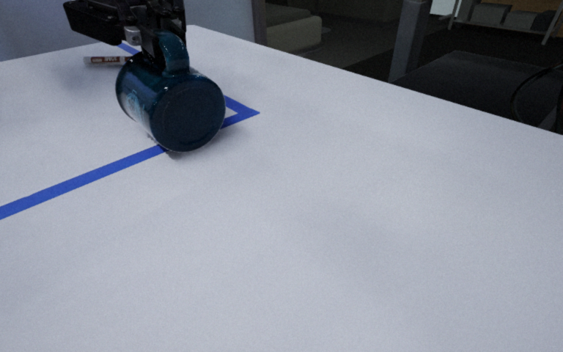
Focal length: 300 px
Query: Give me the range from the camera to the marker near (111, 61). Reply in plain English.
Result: It's 64.8 cm away.
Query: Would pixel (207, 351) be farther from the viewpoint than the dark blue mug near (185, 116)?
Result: no
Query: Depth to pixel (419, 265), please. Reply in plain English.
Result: 24.3 cm from the camera.
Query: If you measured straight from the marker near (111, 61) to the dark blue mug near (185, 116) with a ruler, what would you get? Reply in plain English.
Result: ~43.1 cm
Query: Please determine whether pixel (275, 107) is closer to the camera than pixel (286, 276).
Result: no
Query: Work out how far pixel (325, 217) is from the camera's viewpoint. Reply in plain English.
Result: I'd say 28.7 cm.
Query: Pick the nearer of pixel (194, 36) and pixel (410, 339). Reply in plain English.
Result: Pixel (410, 339), it seems.
